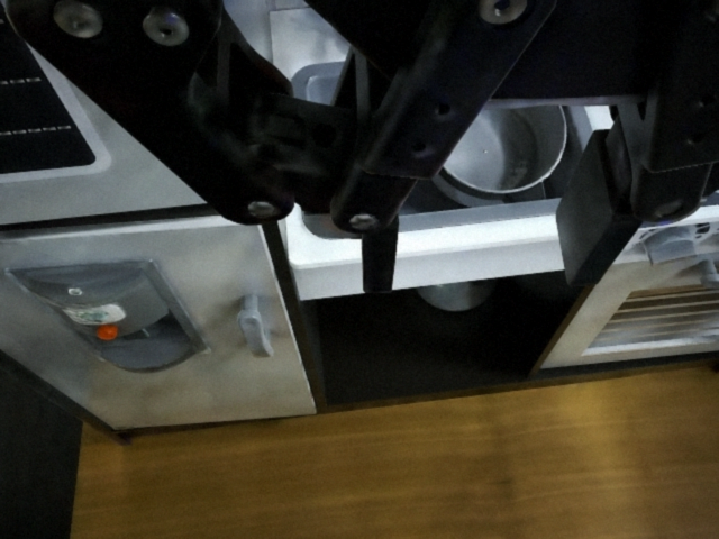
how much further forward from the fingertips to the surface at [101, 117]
5.8 inches
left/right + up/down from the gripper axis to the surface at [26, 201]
left 9.7 inches and up 5.7 inches
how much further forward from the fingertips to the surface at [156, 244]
10.8 inches
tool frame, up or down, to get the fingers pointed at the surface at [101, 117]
up
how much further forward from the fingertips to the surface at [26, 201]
8.6 inches
